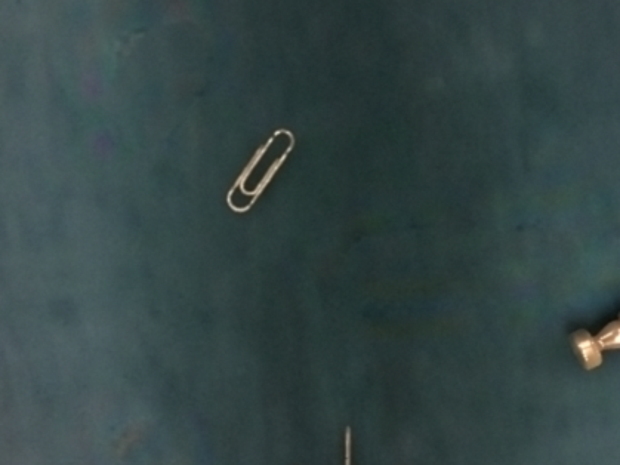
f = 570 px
<question>Quick check: how far is pixel (145, 301) from pixel (302, 216), in cm? Tell me briefly.</question>
<answer>They're about 5.4 cm apart.</answer>
<question>What's the as-the-crow-flies distance from pixel (614, 219) to pixel (598, 178), in cm? Tell me briefly.</question>
<answer>It comes to 1.3 cm.</answer>
<question>How much distance separates the camera from pixel (64, 453), in cm? Tell me briefly.</question>
<answer>I'd estimate 18.9 cm.</answer>
<question>What's the camera's distance to pixel (302, 216), in cm? Tell me briefly.</question>
<answer>Looks like 17.2 cm.</answer>
<question>What's the camera's distance to pixel (614, 219), in cm? Tell me briefly.</question>
<answer>Somewhere near 16.1 cm.</answer>
<question>Tell me the distance from the viewpoint to pixel (145, 301). Use cm. Tell me briefly.</question>
<answer>Estimated at 18.0 cm.</answer>
